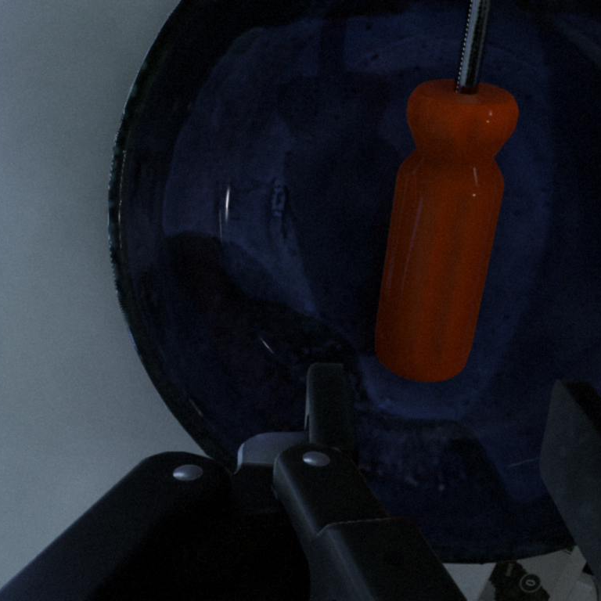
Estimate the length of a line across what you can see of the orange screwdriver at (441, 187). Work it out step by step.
Actual size ≈ 3.0 cm
Endpoints: (396, 179), (501, 199)
Apparent size = √((501 - 396)² + (199 - 179)²) = 107 px
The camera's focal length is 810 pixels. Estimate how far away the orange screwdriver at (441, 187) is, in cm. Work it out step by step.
Depth = focal length · actual size / apparent size = 810 · 3.0 / 107 = 22.7 cm
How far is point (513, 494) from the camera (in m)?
0.248
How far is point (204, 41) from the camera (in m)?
0.221
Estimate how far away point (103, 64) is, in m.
0.279
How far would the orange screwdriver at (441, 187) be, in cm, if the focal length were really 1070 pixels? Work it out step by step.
Depth = focal length · actual size / apparent size = 1070 · 3.0 / 107 = 30.0 cm
